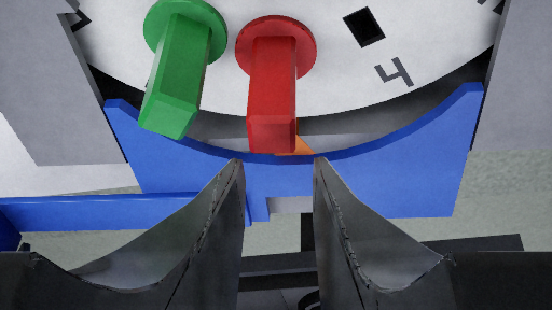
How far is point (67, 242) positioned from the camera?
1.661 metres

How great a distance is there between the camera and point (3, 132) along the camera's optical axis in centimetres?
26.7

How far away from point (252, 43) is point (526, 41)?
7.9cm

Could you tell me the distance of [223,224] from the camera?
11.4 cm

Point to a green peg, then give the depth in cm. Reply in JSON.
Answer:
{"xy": [191, 39], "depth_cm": 15.8}

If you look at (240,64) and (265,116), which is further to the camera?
(240,64)

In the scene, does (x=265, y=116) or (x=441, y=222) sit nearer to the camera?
(x=265, y=116)

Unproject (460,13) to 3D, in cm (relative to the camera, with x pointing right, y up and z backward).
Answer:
(5.4, 4.1, -16.3)

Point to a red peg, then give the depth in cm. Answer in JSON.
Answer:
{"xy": [274, 71], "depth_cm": 15.7}

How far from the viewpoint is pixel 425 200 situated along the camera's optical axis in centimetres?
21.8

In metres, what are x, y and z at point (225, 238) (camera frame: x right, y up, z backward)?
(-0.010, -0.017, -0.117)

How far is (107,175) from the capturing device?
0.952ft

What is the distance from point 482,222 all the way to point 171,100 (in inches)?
58.87

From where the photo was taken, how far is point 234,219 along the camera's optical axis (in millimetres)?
129

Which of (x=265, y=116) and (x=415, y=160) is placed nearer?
(x=265, y=116)

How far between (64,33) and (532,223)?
1.550 m

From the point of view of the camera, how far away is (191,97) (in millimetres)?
145

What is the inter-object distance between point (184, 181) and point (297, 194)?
0.142ft

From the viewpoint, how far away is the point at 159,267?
7.8 cm
